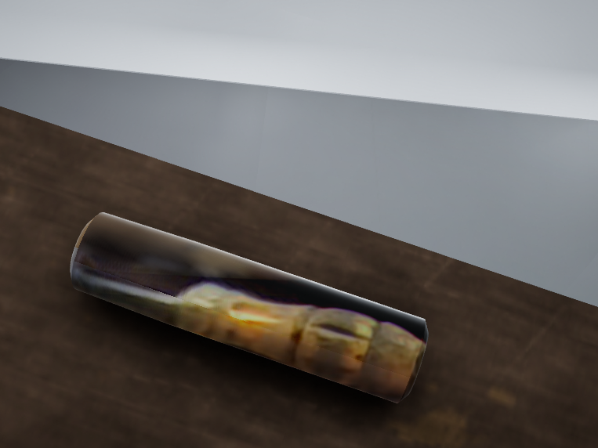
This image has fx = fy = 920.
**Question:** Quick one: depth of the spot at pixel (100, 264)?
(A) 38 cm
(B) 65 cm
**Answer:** (A) 38 cm

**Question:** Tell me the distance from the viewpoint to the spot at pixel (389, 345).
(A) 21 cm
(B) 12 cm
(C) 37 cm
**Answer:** (C) 37 cm

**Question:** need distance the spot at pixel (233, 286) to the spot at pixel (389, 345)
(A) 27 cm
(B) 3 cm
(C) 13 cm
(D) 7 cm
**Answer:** (D) 7 cm

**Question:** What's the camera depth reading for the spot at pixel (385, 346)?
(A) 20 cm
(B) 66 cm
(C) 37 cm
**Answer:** (C) 37 cm

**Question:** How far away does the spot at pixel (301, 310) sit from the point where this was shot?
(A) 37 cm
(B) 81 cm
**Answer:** (A) 37 cm

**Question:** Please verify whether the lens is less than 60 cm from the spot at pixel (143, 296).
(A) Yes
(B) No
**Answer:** (A) Yes

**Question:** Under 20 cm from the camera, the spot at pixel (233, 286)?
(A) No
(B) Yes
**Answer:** (A) No

